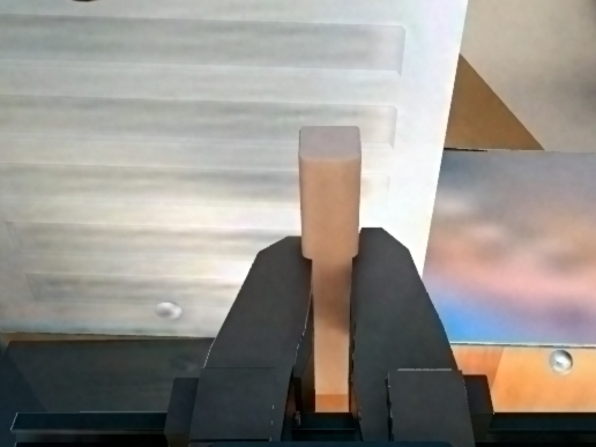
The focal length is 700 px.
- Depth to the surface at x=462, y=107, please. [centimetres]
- The surface at x=462, y=107 sits about 24.9 cm away.
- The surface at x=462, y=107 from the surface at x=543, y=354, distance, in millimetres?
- That's roughly 96 mm.
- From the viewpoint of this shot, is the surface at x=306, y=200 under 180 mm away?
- Yes
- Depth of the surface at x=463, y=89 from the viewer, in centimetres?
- Estimated at 24.3 cm.
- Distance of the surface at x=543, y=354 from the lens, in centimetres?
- That's 19.5 cm.
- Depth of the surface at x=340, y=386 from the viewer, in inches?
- It's about 6.1 in away.
